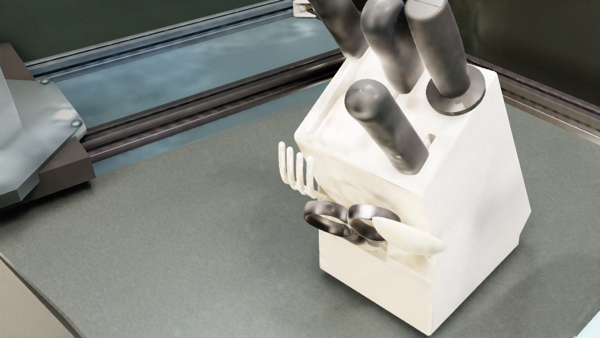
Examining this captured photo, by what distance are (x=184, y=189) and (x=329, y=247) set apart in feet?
0.451

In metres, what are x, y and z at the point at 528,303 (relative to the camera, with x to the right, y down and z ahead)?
(0.122, 0.072, 0.310)

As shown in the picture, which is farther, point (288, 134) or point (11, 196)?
point (288, 134)

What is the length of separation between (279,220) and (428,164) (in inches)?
6.49

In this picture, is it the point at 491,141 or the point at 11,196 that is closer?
the point at 491,141

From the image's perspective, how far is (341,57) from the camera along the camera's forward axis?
1.774ft

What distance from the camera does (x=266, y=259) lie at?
1.134ft

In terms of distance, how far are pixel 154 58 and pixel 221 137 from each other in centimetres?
19.1

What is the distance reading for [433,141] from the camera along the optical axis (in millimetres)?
232

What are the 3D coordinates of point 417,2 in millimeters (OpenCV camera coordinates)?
(40, -56, 196)

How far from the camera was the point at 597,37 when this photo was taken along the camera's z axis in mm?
434

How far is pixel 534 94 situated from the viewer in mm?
468

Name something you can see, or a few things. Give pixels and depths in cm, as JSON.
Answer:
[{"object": "toy fork", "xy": [312, 194], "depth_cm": 26.7}, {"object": "toy spoon", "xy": [393, 233], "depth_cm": 22.1}, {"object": "sharpening steel", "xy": [435, 42], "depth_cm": 20.0}]

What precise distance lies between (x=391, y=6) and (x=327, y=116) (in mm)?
72

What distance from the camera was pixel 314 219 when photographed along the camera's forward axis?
10.61 inches

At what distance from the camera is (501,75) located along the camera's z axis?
496mm

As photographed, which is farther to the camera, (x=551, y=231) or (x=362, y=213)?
(x=551, y=231)

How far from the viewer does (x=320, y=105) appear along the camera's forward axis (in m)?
0.265
